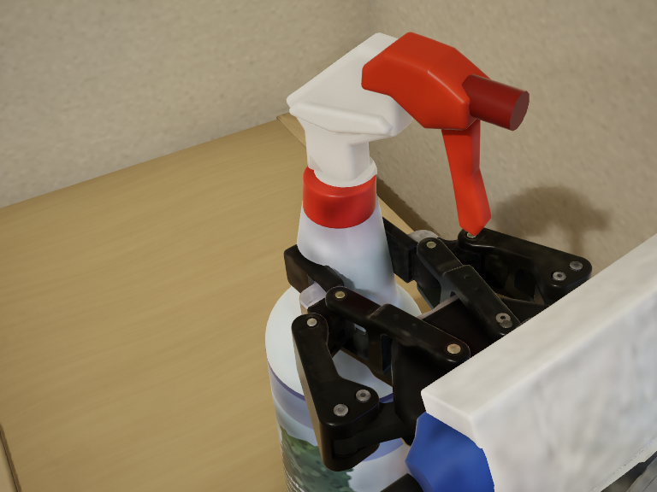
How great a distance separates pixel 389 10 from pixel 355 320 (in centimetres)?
55.0

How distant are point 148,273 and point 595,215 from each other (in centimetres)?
37.6

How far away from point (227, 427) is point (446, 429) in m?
0.404

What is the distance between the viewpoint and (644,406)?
0.606 feet

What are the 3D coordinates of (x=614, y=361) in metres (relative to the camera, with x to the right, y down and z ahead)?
(0.066, 0.027, 0.178)

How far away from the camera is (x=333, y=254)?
13.15 inches

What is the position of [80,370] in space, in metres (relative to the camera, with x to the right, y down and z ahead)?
(-0.190, 0.095, 0.595)

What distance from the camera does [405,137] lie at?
843 millimetres

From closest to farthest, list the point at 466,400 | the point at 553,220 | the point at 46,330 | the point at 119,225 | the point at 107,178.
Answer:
the point at 466,400
the point at 46,330
the point at 553,220
the point at 119,225
the point at 107,178

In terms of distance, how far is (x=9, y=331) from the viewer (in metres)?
0.627

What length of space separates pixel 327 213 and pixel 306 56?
53.7 centimetres

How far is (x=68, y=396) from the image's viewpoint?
57.6cm

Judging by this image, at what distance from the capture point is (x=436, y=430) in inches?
6.70

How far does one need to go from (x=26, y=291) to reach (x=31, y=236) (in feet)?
0.245

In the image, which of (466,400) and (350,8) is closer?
(466,400)

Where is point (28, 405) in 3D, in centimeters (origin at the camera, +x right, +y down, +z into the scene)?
(-22.1, 11.8, 57.2)

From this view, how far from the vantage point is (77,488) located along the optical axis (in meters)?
0.519

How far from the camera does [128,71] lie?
28.81 inches

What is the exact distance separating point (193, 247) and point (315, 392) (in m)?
0.437

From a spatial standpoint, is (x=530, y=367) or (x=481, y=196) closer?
(x=530, y=367)

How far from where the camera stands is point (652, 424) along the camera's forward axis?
0.187m

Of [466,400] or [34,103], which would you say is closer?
[466,400]

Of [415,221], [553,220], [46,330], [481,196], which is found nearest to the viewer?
[481,196]
